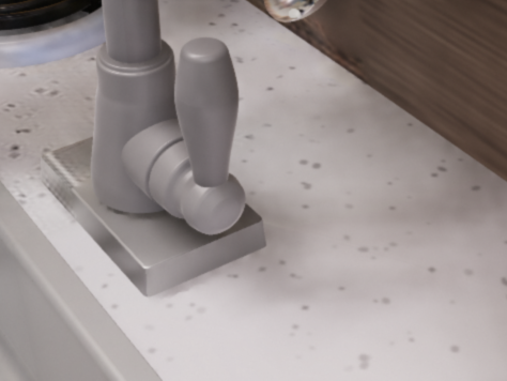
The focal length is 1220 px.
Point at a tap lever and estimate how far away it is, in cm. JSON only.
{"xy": [208, 111], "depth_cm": 40.9}
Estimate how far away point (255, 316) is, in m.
0.449
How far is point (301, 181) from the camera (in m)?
0.517
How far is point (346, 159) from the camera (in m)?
0.529
